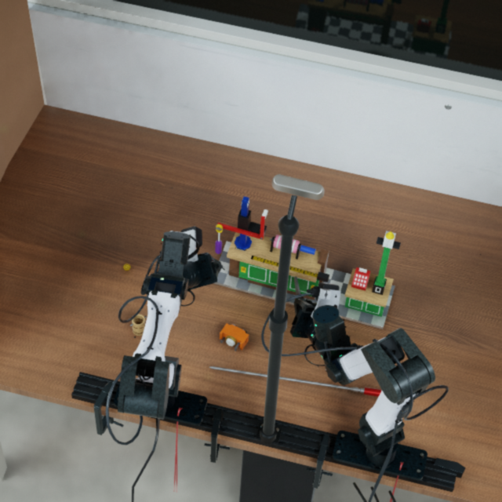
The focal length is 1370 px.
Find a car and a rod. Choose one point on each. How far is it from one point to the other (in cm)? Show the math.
Car: pixel (234, 332), depth ≈ 314.7 cm
Rod: pixel (376, 393), depth ≈ 308.8 cm
Gap across the image ≈ 34.6 cm
Depth gap = 314.7 - 308.8 = 5.9 cm
Total distance = √(gap across the image² + depth gap²) = √(34.6² + 5.9²) = 35.1 cm
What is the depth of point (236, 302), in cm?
322.6
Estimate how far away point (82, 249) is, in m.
3.294
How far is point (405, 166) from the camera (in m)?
3.378
